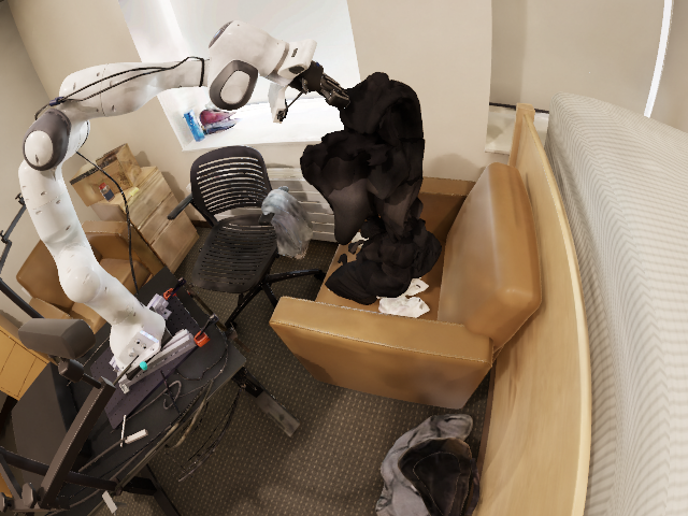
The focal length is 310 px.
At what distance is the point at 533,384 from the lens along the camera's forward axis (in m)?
0.627

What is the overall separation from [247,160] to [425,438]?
1448mm

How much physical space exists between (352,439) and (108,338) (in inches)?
43.39

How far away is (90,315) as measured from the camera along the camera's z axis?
4.627ft

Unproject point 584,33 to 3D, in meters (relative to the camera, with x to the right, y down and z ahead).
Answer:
(1.114, -1.039, 0.870)

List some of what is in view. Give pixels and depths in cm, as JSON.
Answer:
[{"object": "grey-blue cloth", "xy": [295, 215], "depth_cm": 135.5}, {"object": "black garment", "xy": [380, 139], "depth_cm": 68.0}, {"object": "black chair", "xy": [247, 255], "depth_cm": 148.5}]

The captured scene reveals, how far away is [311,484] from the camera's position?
1128 mm

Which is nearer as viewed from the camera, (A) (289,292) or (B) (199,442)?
(B) (199,442)

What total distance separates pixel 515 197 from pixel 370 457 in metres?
1.187

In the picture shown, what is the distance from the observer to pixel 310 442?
1.262 metres

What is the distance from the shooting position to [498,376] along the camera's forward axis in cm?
104.0

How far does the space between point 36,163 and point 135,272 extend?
148.6cm

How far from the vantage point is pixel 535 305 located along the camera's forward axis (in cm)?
64.6

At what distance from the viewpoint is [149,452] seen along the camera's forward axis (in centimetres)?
62.4

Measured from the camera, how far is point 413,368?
2.864 feet

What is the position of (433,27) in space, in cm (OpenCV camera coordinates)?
(32.9, -84.6, 89.6)

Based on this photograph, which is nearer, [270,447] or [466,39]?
[466,39]

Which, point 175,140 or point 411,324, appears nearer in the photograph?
point 411,324
